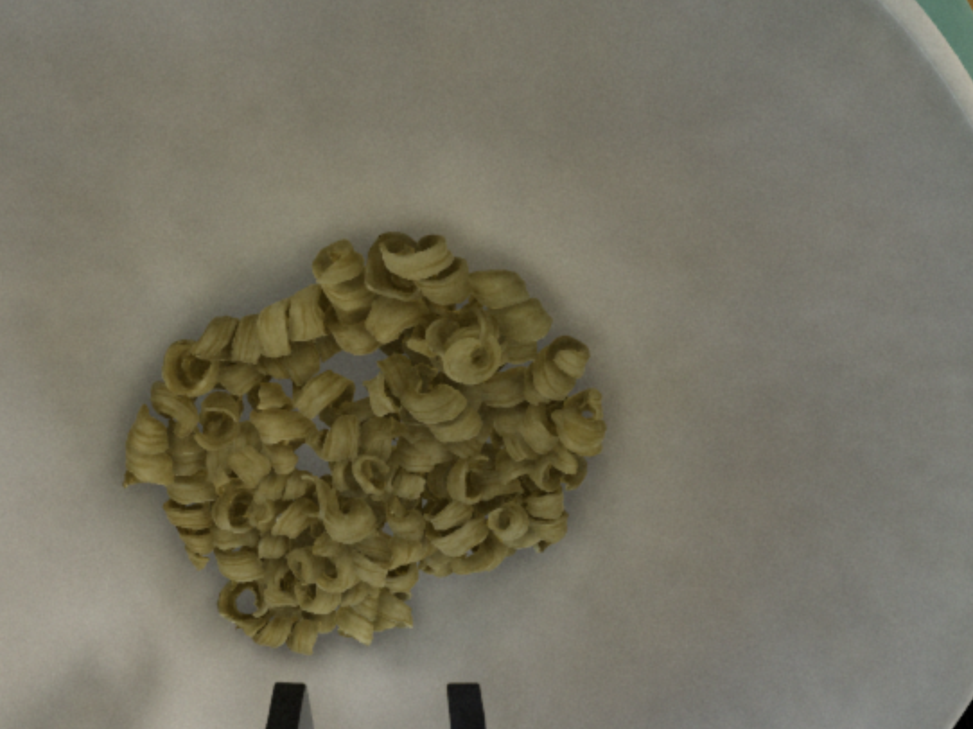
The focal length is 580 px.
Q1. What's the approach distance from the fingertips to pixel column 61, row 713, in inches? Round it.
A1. 1 in

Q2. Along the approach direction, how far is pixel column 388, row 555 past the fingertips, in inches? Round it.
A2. 4 in

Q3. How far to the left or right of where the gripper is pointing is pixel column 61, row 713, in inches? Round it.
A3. left: 4 in

